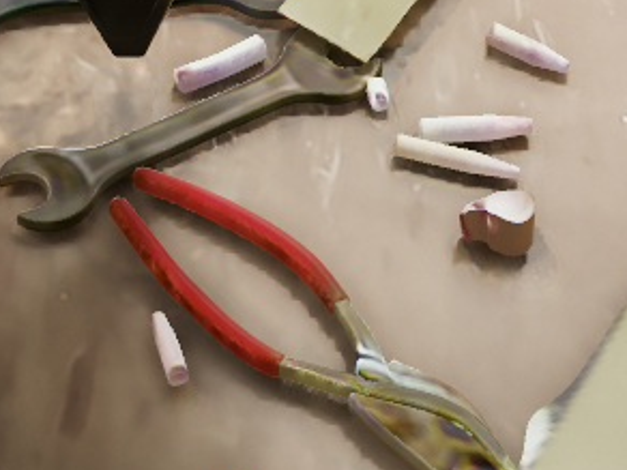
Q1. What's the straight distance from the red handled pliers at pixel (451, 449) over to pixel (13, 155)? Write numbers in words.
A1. nineteen centimetres

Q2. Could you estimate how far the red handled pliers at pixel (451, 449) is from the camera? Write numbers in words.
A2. one hundred twenty-nine centimetres

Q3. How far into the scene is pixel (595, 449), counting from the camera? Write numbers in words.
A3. one hundred twenty-nine centimetres

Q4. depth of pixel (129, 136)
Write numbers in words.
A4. one hundred thirty-seven centimetres

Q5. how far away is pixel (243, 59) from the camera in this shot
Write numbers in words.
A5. one hundred forty centimetres

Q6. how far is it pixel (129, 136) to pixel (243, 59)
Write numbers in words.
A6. five centimetres

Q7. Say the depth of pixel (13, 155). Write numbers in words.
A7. one hundred thirty-seven centimetres

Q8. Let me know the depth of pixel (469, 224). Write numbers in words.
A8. one hundred thirty-five centimetres

